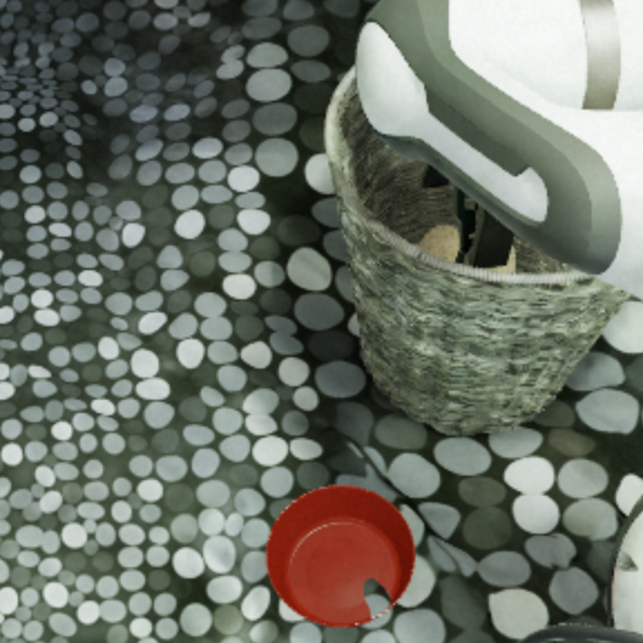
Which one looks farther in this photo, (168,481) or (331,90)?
(331,90)

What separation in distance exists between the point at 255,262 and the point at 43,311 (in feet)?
0.677

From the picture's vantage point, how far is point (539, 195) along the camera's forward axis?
634 mm

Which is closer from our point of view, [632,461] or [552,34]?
[552,34]

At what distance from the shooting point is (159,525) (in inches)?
45.00

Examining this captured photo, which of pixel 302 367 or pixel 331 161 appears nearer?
pixel 331 161

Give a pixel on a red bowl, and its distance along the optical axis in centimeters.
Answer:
(318, 550), 110.2 centimeters

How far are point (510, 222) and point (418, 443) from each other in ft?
1.753

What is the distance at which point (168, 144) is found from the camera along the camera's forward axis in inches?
53.56

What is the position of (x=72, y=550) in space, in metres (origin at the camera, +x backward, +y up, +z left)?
(-1.129, -0.197, 0.214)

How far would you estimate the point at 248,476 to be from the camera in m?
1.154

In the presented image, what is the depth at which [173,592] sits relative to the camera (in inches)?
43.90

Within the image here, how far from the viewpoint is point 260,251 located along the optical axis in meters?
1.291

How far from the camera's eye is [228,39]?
4.725ft

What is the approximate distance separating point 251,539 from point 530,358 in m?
0.281

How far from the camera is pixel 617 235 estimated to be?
605 millimetres

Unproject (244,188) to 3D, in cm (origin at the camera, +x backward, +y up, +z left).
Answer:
(-132.4, 13.1, 7.6)

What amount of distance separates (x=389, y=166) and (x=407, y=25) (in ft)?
1.412
